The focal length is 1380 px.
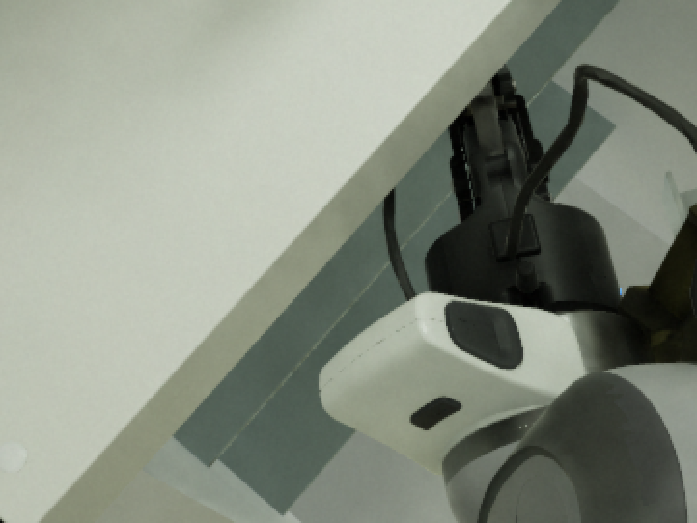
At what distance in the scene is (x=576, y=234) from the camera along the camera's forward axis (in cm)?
53.1

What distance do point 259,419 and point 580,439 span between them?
69.5 cm

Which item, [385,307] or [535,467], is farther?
[385,307]

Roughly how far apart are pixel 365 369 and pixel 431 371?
2.4 centimetres

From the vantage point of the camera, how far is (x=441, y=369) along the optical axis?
1.556 ft

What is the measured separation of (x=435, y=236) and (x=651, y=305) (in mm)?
581

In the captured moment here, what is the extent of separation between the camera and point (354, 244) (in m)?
0.876

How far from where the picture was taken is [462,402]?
487 millimetres

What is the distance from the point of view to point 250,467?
1061 mm

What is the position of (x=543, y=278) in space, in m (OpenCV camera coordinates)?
(0.073, 0.007, 0.516)

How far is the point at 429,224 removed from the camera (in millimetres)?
1100

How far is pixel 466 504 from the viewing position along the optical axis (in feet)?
1.633

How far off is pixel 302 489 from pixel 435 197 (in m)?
0.286

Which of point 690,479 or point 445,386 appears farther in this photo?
point 445,386

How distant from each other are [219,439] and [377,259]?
0.480 ft

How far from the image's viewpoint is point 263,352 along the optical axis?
86.3cm

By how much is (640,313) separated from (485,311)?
0.070 metres

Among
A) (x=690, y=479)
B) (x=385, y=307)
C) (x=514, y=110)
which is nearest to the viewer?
(x=690, y=479)

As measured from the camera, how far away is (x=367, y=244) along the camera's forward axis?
2.868 ft

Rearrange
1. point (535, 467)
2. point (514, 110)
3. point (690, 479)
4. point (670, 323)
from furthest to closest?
point (514, 110)
point (670, 323)
point (535, 467)
point (690, 479)

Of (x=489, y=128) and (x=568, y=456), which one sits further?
(x=489, y=128)

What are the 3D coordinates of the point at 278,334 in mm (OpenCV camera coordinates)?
(-43, 45, 865)

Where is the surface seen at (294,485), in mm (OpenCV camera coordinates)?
(-40, 168, 1051)
